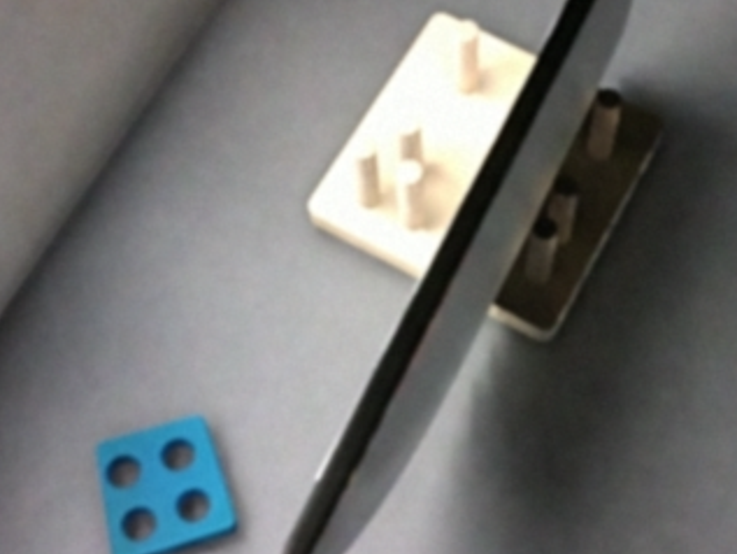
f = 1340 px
What depth would a depth sensor at the camera report for the kitchen knife seen at column 600, row 10 in centimeters? Return JSON.

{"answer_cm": 42.4}

quick q: the blue block seen at column 145, row 450 under 40 cm from the cam? Return JSON.

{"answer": false}

Where along the depth axis is point column 43, row 529, counting from the camera in centimeters? Return JSON.

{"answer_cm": 48.4}

Work out how far point column 394, row 226 is from the camera's viewpoint. I need it in centimeters. Return JSON.

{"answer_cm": 51.8}

100 cm — is point column 310, row 343 closer than that to the camera? Return JSON.

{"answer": true}

Camera distance of point column 366, row 226 in centimeters? Return JSON.

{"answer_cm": 51.8}

